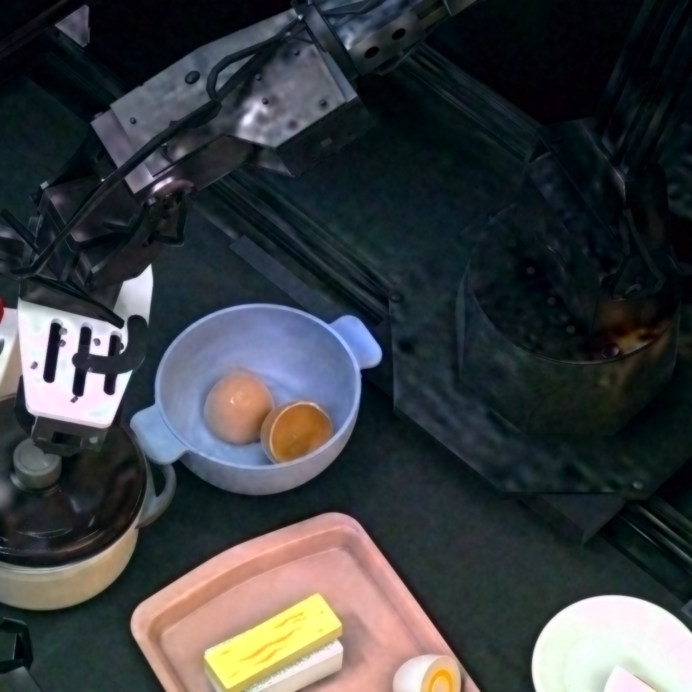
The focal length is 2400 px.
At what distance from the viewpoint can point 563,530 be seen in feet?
4.566

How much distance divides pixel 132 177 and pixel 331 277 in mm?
428

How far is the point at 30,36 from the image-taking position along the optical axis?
63.49 inches

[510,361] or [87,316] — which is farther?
[510,361]

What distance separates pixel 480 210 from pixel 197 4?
10.23 inches

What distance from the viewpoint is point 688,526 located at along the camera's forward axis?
1.398m

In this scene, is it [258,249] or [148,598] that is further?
[258,249]

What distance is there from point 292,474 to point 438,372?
0.386ft

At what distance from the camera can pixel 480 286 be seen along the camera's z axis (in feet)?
4.517

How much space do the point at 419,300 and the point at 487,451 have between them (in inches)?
4.50

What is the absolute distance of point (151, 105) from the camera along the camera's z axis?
110.1cm

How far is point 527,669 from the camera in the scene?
135.8 cm

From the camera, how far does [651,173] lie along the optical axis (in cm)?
129.5

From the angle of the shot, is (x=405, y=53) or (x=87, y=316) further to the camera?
(x=87, y=316)

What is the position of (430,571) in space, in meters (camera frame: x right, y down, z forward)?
(0.049, 0.131, 1.393)

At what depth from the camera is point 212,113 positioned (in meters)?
1.074

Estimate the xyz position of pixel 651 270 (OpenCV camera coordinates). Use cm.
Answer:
(16.5, -4.1, 130.1)
